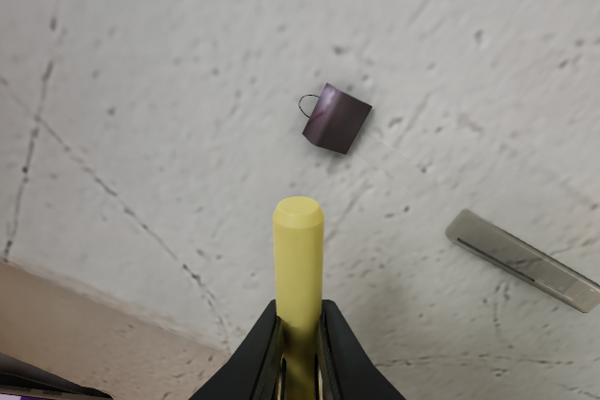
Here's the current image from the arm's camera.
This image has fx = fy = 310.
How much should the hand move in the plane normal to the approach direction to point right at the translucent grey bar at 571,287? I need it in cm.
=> right 11.1, down 1.1
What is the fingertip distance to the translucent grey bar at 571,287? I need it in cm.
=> 11.5
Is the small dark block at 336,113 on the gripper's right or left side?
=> right
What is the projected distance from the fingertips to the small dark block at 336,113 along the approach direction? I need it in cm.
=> 2.7
